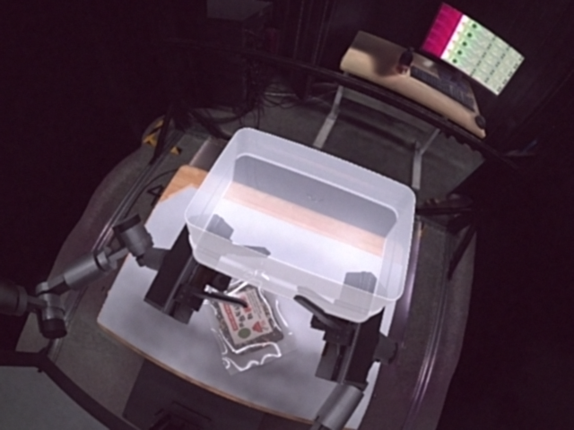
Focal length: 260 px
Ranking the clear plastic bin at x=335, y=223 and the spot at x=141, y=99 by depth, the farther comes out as the spot at x=141, y=99.
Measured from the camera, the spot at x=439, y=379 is 1.11 metres away.
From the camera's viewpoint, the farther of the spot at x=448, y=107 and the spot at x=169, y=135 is the spot at x=169, y=135.
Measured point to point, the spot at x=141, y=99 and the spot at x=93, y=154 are 0.52 metres apart.
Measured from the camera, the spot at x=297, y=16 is 1.49 metres away.
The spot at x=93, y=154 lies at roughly 1.31 metres from the camera.
